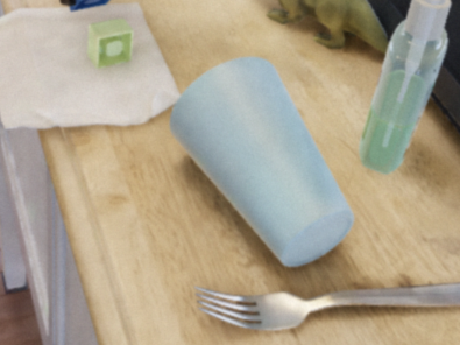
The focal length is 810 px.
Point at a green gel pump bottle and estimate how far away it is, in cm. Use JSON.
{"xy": [396, 127], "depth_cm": 58.9}
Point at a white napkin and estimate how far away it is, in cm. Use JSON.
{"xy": [20, 61], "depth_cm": 65.5}
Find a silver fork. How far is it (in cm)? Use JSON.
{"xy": [269, 315], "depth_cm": 49.9}
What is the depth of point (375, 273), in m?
0.541
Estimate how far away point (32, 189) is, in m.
1.043
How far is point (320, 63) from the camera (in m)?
0.721
